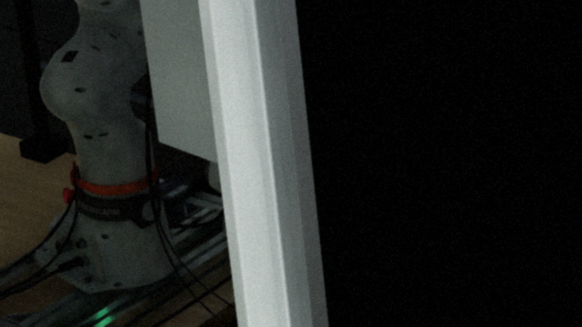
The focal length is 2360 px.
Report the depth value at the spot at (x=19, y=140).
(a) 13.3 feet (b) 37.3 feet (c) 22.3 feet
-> (a) 13.3 feet
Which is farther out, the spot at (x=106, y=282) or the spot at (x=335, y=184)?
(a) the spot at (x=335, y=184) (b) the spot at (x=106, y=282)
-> (b) the spot at (x=106, y=282)
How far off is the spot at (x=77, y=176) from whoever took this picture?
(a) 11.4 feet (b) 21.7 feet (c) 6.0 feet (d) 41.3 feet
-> (a) 11.4 feet
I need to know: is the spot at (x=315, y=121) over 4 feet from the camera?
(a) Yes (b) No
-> (a) Yes
